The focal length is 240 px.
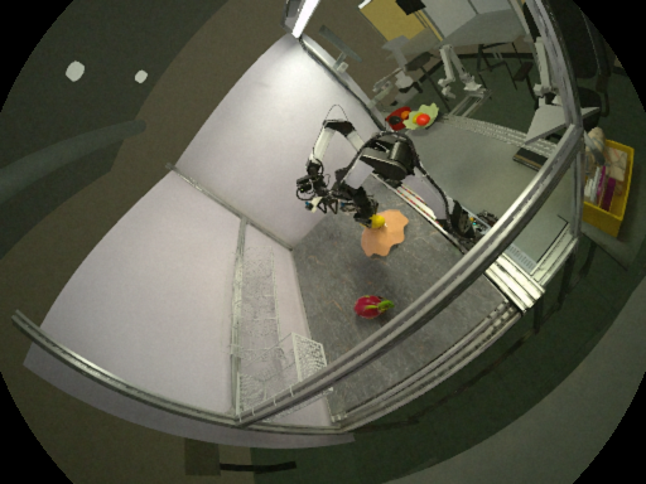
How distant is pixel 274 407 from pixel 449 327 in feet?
1.74

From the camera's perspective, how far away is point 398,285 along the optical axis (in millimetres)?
847

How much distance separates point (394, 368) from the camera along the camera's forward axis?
2.203ft

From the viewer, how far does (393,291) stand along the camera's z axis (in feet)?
2.78

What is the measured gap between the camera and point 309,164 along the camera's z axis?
1.06 m

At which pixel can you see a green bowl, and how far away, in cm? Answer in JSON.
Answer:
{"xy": [430, 111], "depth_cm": 121.1}

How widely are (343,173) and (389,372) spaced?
0.66 meters

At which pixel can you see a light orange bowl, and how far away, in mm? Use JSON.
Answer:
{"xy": [370, 242], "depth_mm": 1008}

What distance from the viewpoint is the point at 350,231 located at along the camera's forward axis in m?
1.24

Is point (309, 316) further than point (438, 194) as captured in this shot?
Yes

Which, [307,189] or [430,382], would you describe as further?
[307,189]

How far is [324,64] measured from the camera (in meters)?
1.07

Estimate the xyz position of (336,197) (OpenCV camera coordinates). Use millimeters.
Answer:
(50, -169, 894)

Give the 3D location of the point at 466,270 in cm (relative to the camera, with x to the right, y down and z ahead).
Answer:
(20.4, 4.0, 29.8)

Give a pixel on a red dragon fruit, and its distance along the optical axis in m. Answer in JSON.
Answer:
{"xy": [370, 305], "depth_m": 0.791}

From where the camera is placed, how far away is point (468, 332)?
57.1cm

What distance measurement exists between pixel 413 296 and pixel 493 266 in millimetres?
295

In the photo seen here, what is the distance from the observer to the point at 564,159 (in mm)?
224

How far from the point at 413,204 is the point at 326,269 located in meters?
0.54

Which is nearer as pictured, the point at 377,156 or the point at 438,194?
the point at 377,156
